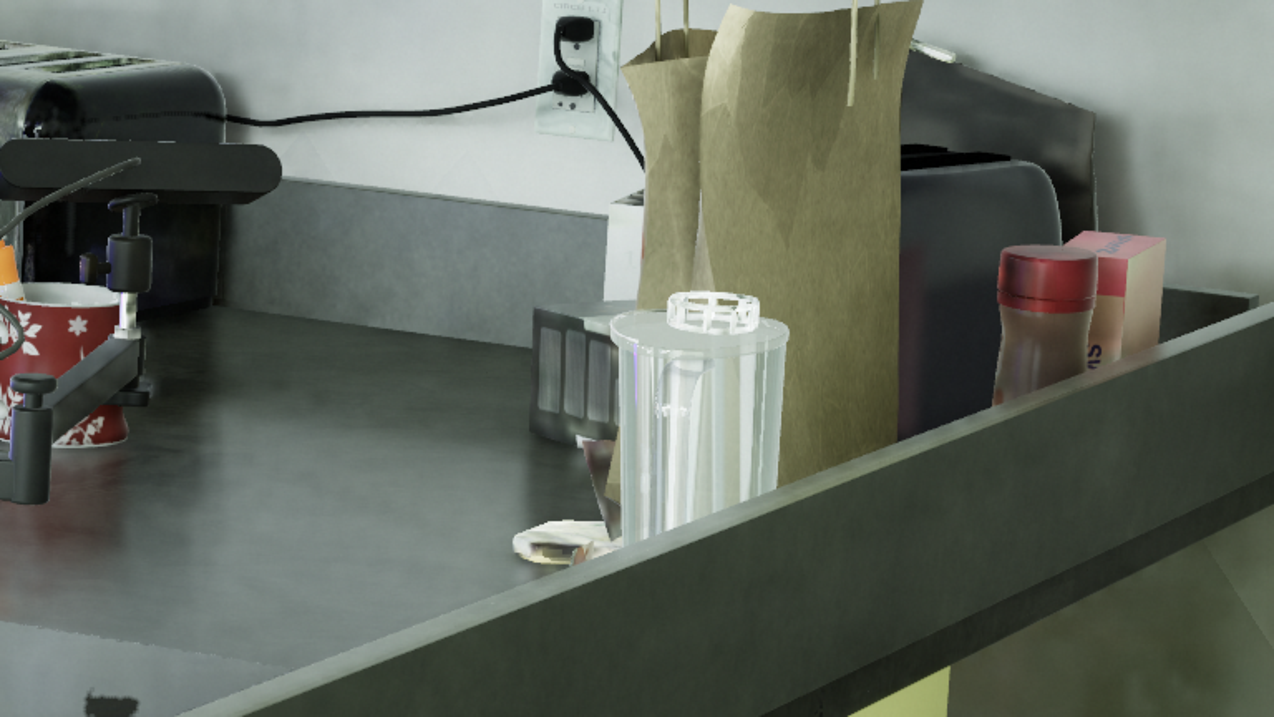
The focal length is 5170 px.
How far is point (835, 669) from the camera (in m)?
2.80
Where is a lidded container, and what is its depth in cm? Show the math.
Position in the image: (722, 334)
Endpoints: (610, 326), (785, 326)
Size in pixels = 785 - 610 = 175 px
True size: about 10.0 cm
Distance = focal length * true size / size in pixels = 5170 * 10.0 / 175 = 295.4 cm
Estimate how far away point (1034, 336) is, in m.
3.21
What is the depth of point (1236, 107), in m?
3.58
